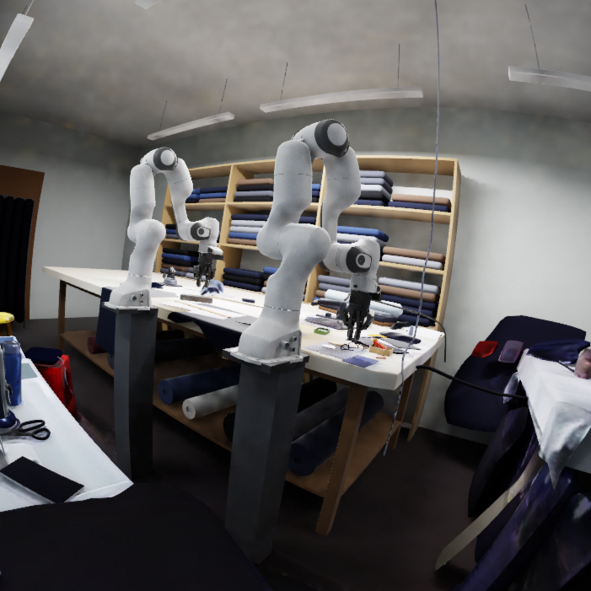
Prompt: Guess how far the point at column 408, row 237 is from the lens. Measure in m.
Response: approximately 2.70 m

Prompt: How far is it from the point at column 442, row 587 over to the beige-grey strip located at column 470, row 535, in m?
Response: approximately 0.26 m

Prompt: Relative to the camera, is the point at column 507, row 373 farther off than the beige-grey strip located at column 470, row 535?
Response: yes

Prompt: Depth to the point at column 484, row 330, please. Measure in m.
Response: approximately 2.37 m

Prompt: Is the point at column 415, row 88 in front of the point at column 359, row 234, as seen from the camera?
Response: yes

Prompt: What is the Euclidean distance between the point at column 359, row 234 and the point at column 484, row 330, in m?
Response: approximately 1.25 m

